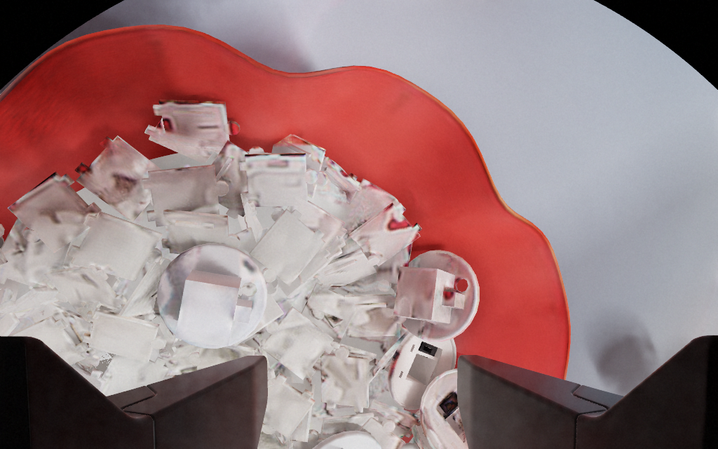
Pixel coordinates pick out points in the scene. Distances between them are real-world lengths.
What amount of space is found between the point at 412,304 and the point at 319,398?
51mm

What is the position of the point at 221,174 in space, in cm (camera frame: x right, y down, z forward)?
(-4.2, -1.5, 16.1)

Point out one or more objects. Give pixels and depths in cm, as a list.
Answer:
- white housing (444, 307): 18.0 cm
- clear round disc (184, 302): 14.7 cm
- flat rectangular plate (180, 196): 15.5 cm

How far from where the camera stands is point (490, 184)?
0.514 ft

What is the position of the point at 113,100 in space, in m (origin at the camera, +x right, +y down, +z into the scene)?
(-0.069, -0.035, 0.148)

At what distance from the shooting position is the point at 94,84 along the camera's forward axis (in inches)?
5.56

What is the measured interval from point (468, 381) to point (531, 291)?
9.3cm

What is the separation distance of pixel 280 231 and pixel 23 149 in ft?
0.238

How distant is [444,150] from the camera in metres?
0.165

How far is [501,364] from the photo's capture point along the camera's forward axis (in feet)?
0.328

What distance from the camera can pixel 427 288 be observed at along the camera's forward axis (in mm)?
176

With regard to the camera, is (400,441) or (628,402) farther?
(400,441)

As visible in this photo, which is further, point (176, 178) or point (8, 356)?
point (176, 178)

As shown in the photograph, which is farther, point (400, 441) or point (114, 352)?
point (400, 441)

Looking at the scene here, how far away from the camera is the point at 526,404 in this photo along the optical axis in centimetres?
7.7

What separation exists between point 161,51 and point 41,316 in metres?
0.092

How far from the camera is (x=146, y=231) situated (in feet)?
0.503

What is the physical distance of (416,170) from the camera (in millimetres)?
176
